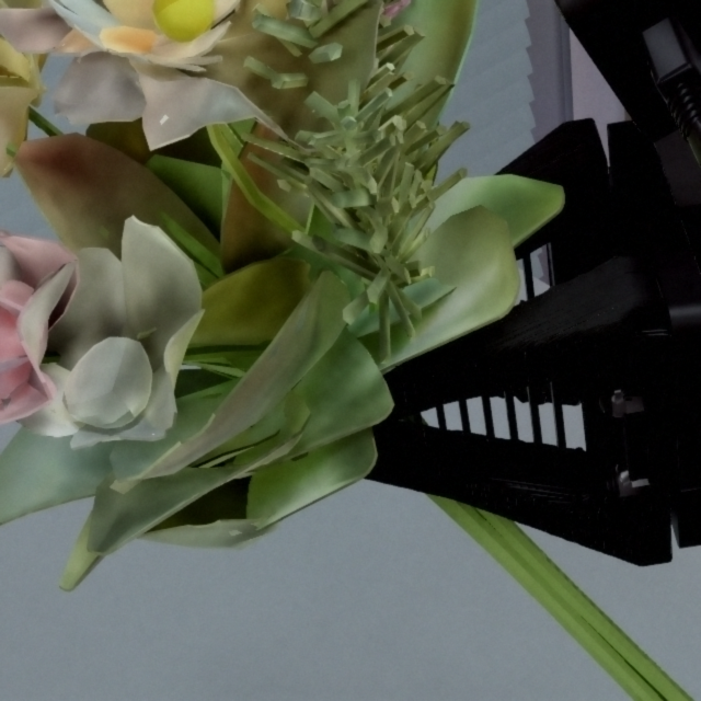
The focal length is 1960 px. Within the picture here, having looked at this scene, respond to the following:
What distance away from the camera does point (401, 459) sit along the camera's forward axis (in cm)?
40.5

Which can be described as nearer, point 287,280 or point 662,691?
point 287,280

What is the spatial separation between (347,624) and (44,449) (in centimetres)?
58.3

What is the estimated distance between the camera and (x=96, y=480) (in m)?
0.401

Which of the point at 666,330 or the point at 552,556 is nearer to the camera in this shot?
the point at 666,330

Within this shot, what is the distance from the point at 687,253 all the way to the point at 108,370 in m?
0.117

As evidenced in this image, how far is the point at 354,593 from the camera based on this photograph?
0.991 m

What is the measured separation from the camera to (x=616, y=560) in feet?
3.237

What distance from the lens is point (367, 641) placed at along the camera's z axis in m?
0.964

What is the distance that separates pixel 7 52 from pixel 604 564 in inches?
25.75

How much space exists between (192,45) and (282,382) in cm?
6.4

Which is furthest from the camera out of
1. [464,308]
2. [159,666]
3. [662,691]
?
[159,666]

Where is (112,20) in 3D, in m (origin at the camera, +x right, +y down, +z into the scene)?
(-0.039, -0.054, 0.324)

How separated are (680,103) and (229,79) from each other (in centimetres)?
8.1

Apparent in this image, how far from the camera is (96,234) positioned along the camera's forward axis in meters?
0.377

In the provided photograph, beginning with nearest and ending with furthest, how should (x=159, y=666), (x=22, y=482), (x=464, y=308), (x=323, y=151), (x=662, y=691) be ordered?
(x=323, y=151)
(x=464, y=308)
(x=22, y=482)
(x=662, y=691)
(x=159, y=666)

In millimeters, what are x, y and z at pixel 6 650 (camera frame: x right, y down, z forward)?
(-174, 151, 990)

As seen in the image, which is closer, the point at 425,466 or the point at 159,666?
the point at 425,466

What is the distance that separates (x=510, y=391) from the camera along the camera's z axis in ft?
1.297

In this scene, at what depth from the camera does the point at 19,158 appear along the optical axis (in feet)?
1.241

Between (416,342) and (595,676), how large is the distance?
23.02 inches

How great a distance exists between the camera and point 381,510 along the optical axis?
103.6cm

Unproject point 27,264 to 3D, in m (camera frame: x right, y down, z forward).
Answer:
(-0.058, -0.015, 0.352)
